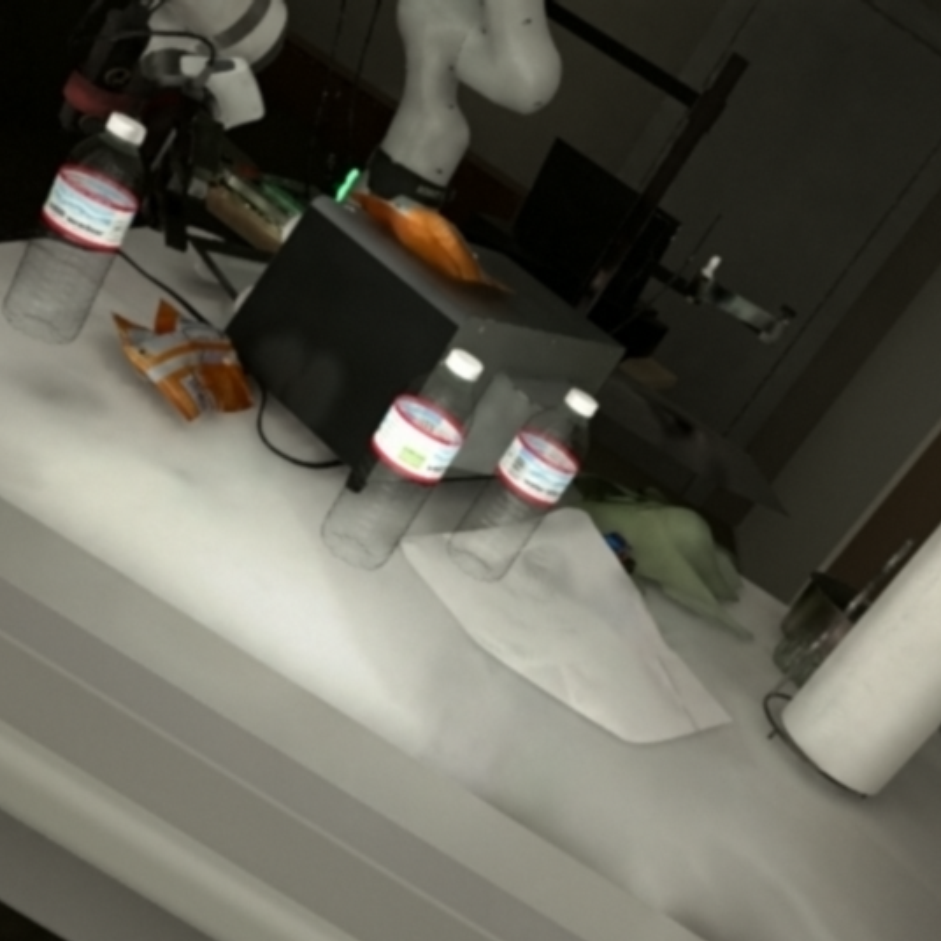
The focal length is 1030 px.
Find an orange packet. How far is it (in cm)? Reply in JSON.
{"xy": [185, 355], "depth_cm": 87.8}
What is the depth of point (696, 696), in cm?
100.3
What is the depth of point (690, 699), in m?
0.989
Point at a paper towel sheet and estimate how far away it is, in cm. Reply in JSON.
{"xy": [639, 687], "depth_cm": 93.9}
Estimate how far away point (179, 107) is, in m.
1.039
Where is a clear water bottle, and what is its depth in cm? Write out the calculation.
Location: (429, 404)
Endpoints: (341, 559), (459, 373)
Apparent size = √((459 − 341)² + (559 − 373)²) = 220 px
Physical size ≈ 18.0 cm
Depth = focal length × physical size / apparent size = 1030 × 18.0 / 220 = 84.3 cm
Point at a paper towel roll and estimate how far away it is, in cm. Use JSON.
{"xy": [940, 597], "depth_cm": 94.3}
